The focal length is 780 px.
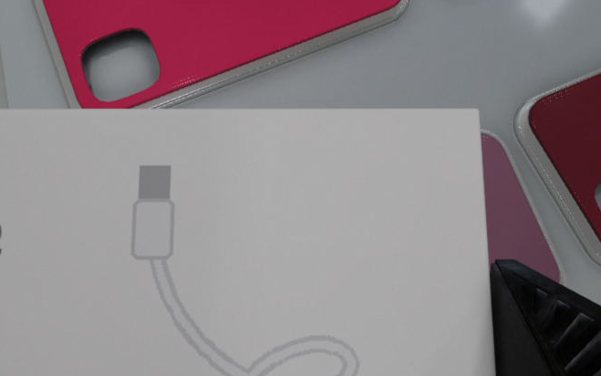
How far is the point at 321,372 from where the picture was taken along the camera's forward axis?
0.097m

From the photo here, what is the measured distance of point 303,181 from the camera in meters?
0.103

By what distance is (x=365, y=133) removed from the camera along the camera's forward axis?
0.343ft

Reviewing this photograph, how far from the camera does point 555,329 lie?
0.289ft

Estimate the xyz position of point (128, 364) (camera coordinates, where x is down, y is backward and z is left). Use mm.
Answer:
(22, -97, 22)

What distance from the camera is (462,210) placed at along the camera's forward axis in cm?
10.2

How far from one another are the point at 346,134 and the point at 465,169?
0.016m

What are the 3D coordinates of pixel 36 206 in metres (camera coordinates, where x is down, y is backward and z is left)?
(0.002, -0.101, 0.035)

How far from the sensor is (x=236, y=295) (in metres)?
0.099

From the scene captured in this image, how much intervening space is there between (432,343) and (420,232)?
0.047ft

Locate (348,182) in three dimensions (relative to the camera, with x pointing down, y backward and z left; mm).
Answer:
(-1, -103, -6)

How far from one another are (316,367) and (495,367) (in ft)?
0.075

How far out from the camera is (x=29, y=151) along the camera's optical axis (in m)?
0.103

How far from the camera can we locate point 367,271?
10.0 centimetres

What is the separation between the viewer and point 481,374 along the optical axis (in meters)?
0.097

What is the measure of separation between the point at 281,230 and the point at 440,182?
0.022 meters
